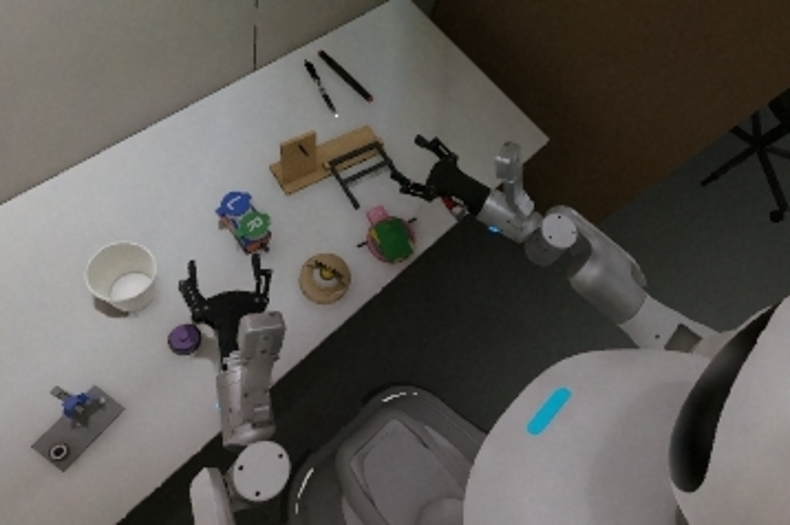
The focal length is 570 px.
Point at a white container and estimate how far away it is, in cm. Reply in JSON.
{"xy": [129, 283], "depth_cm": 90.4}
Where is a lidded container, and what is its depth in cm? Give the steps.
Location: (237, 210)
Endpoints: (225, 195), (262, 237)
Span in pixels = √((262 − 225)² + (237 − 195)²) = 56 px
Physical span ≈ 9.5 cm
Distance from the camera = focal length × physical span / span in pixels = 570 × 9.5 / 56 = 96.7 cm
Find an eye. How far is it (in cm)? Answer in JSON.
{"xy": [323, 290], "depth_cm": 97.0}
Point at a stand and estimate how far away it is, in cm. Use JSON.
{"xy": [334, 155], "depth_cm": 111.5}
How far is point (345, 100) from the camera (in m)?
1.193
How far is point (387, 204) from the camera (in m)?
1.119
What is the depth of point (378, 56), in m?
1.272
